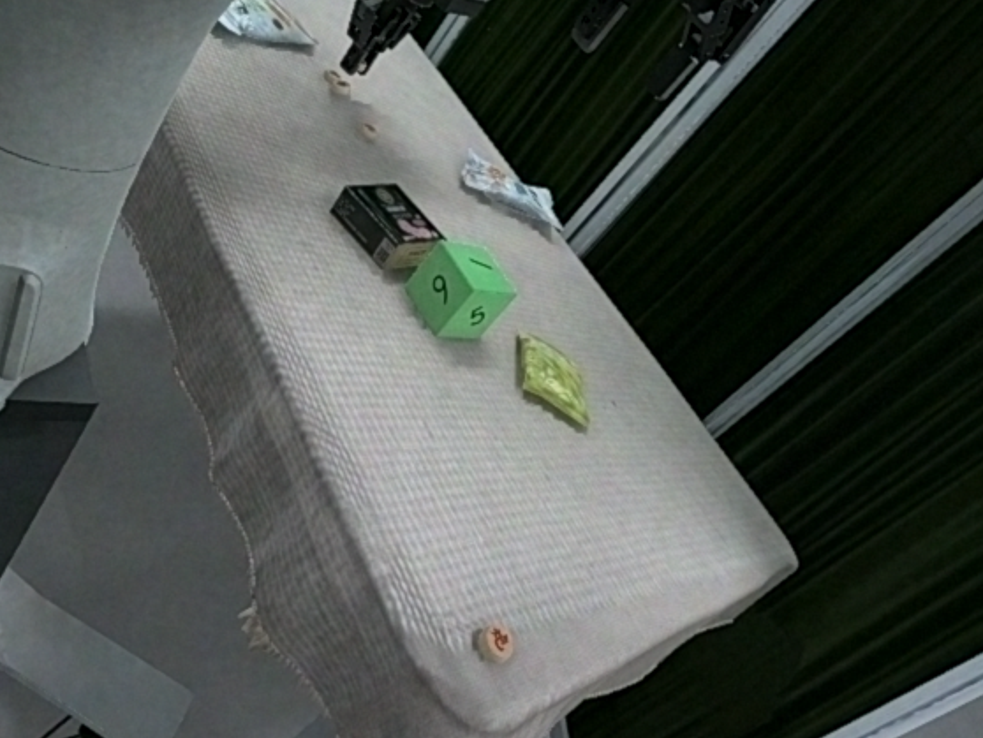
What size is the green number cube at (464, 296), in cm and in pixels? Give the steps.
Physical size ≈ 9.4 cm
Endpoints: (423, 260), (493, 322)
Size in pixels = sqrt((493 - 423)^2 + (322 - 260)^2) = 94 px
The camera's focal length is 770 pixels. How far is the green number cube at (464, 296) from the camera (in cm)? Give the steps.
Distance from the camera = focal length * physical size / size in pixels = 770 * 9.4 / 94 = 77.0 cm
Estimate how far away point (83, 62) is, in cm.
32.3
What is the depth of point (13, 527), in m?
0.527
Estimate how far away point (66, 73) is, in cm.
32.5
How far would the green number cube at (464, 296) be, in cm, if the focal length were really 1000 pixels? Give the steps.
Distance from the camera = focal length * physical size / size in pixels = 1000 * 9.4 / 94 = 100.0 cm
